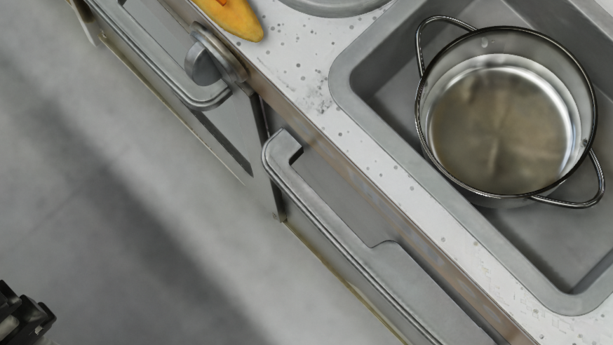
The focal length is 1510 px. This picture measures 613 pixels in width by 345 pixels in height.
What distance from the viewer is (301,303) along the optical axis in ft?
5.278

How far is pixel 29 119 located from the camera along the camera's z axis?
1.675m

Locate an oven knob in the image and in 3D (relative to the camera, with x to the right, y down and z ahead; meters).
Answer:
(199, 67), at (-0.080, -0.078, 1.129)

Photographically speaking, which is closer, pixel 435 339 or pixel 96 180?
pixel 435 339

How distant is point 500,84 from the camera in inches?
44.75

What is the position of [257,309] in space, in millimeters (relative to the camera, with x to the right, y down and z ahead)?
(-52, 146, 1609)

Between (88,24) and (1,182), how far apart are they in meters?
0.199

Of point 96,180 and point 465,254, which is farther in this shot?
point 96,180

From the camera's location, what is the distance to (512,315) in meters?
1.027

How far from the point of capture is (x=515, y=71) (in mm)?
1138

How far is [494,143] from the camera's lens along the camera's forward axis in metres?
1.125

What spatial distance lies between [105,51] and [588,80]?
2.481ft

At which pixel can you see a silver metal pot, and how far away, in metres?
(523, 136), 1.125 metres

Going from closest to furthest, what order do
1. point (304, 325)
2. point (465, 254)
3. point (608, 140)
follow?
point (465, 254), point (608, 140), point (304, 325)

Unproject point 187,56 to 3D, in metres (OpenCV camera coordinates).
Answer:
(-0.089, -0.087, 1.126)

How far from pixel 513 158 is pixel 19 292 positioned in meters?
0.697

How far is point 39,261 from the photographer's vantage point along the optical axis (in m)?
1.632

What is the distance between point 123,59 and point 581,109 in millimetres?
688

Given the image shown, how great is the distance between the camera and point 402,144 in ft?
3.472
